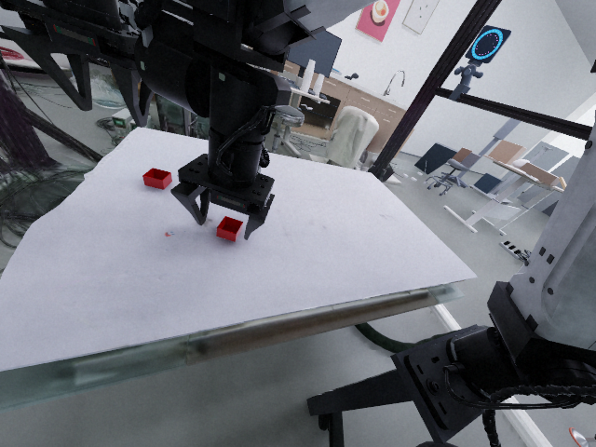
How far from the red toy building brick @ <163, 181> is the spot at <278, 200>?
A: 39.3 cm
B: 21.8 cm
B
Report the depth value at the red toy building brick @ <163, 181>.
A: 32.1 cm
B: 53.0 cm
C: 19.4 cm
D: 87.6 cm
A
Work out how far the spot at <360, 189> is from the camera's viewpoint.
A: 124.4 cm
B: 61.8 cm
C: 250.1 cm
B
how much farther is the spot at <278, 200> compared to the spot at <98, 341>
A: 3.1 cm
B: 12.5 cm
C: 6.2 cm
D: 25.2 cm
D
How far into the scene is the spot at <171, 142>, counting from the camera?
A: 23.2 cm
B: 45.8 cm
B
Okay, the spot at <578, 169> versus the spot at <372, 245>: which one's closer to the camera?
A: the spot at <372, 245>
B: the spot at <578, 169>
B
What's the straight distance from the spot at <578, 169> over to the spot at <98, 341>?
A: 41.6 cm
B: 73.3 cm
A
